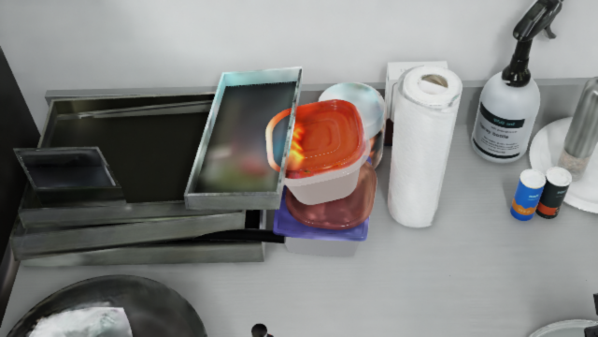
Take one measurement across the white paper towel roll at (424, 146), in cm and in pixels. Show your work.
Real size ≈ 8.9 cm
Edges: (392, 140), (449, 151)
Size in the image = √((449 − 392)² + (151 − 140)²) = 58 px
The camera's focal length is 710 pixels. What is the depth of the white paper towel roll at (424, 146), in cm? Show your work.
Depth = focal length × real size ÷ size in the image = 710 × 8.9 ÷ 58 = 108.9 cm
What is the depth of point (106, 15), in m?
1.189
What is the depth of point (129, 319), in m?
1.106
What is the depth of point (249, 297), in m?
1.129
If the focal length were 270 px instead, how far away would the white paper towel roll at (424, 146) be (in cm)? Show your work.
Depth = focal length × real size ÷ size in the image = 270 × 8.9 ÷ 58 = 41.4 cm
